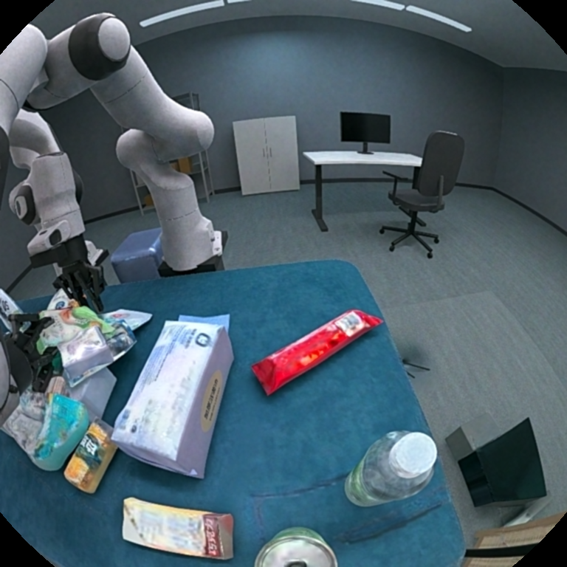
Prompt: Planning a pinch grasp on the red long snack pack located at [275, 374]: how wide is it?
Response: Around 47 mm, I'd say.

Prompt: Camera distance of the red long snack pack located at [275, 374]?
Response: The red long snack pack located at [275, 374] sits about 339 mm away.

